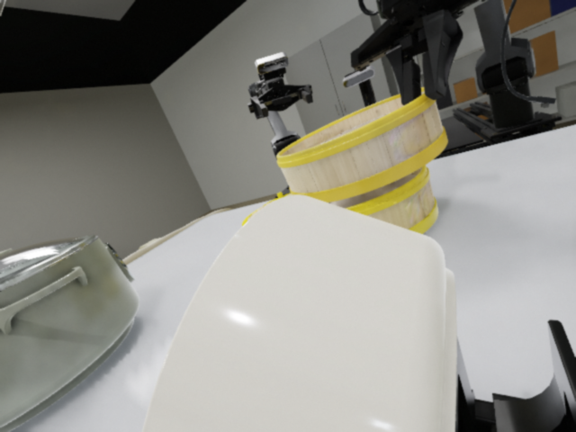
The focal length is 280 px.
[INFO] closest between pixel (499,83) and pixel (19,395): pixel (19,395)
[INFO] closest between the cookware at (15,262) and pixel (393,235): pixel (393,235)
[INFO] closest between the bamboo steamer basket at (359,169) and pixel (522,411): pixel (522,411)
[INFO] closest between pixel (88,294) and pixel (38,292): pixel (38,292)
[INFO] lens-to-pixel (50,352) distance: 0.274 m
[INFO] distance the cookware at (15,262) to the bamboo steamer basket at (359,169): 0.373 m
